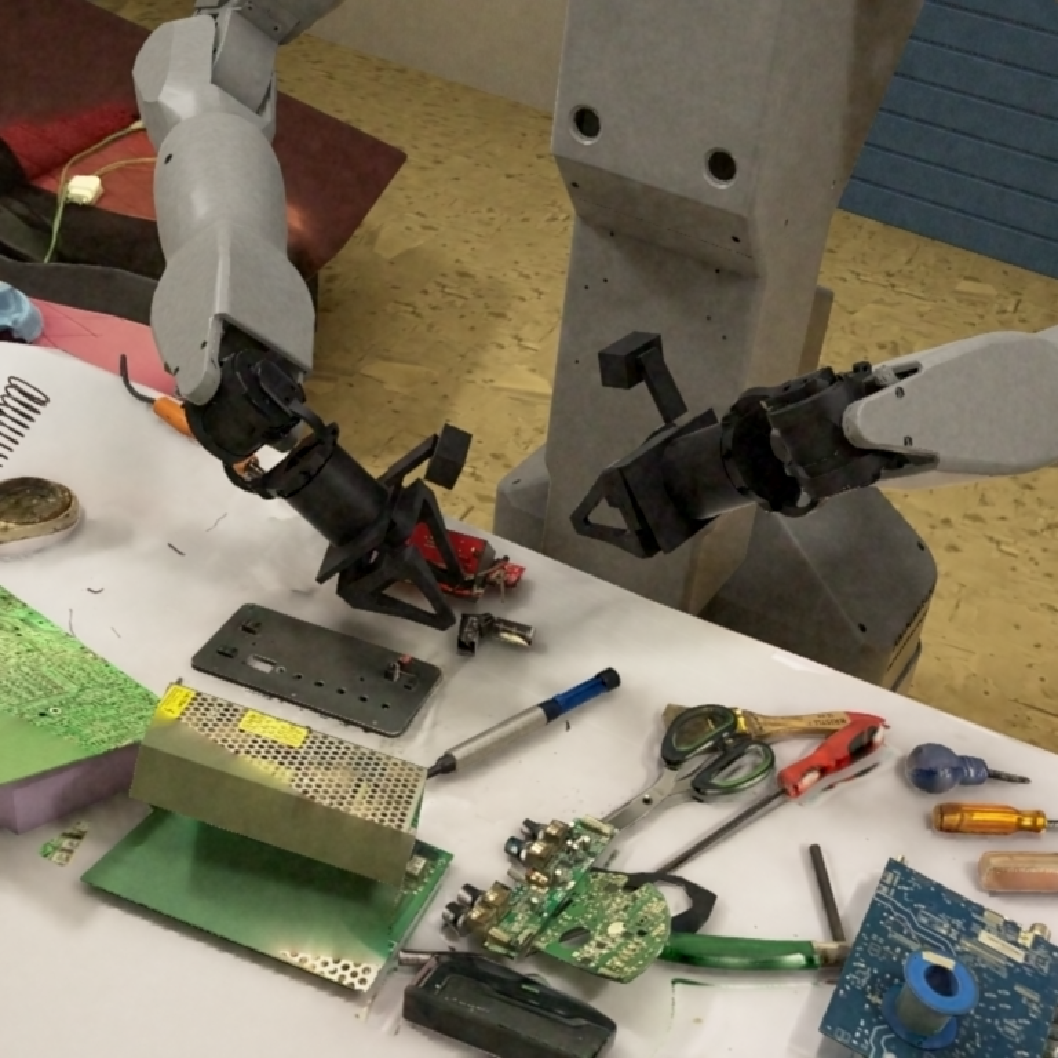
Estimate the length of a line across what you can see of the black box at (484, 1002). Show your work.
Physical span: about 12.2 cm
Edge pixels: (416, 975), (608, 1052)
Span in the image = sqrt((608 - 416)^2 + (1052 - 975)^2) = 207 px
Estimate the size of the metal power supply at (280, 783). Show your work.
Physical span: about 17.7 cm
Edge pixels: (143, 737), (417, 829)
Span in the image = sqrt((417 - 143)^2 + (829 - 737)^2) = 289 px
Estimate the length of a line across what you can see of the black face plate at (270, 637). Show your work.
Physical span: about 17.3 cm
Edge pixels: (213, 633), (422, 705)
Span in the image = sqrt((422 - 213)^2 + (705 - 633)^2) = 221 px
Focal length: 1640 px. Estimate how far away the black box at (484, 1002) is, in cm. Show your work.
Distance from the camera = focal length * physical span / span in the image = 1640 * 12.2 / 207 = 96.7 cm
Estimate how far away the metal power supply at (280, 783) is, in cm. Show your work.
Distance from the camera = focal length * physical span / span in the image = 1640 * 17.7 / 289 = 100.4 cm
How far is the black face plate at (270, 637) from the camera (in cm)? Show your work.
Distance from the camera = focal length * physical span / span in the image = 1640 * 17.3 / 221 = 128.4 cm
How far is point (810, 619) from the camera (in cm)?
172.0
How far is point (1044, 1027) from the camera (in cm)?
101.3
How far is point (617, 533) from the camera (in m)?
1.127
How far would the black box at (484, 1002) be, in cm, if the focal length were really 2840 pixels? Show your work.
Distance from the camera = focal length * physical span / span in the image = 2840 * 12.2 / 207 = 167.4 cm
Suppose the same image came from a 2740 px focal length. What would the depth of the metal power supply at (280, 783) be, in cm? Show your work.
Distance from the camera = focal length * physical span / span in the image = 2740 * 17.7 / 289 = 167.8 cm
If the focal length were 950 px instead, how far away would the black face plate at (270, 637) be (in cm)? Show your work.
Distance from the camera = focal length * physical span / span in the image = 950 * 17.3 / 221 = 74.4 cm
